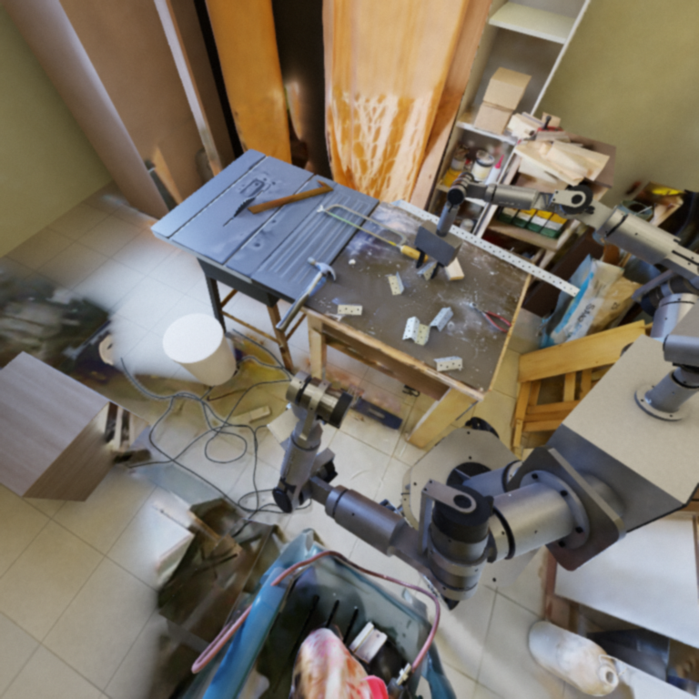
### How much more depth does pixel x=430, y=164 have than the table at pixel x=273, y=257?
Approx. 67.0 centimetres

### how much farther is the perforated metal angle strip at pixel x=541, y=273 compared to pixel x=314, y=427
Approx. 65.2 centimetres

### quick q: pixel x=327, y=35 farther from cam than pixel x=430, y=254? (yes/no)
Yes

